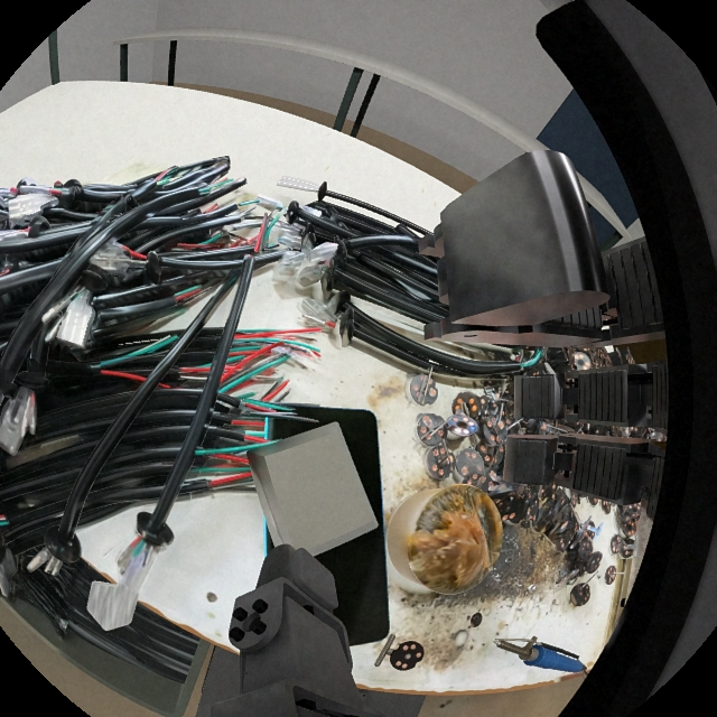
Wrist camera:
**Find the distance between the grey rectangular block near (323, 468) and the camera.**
157 mm

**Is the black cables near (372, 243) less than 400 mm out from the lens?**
Yes

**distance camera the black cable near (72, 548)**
97 mm

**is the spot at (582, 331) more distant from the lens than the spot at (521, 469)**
No

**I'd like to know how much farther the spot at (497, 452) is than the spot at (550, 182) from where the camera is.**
186 mm

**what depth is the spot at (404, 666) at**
132 mm

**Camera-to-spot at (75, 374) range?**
126 mm

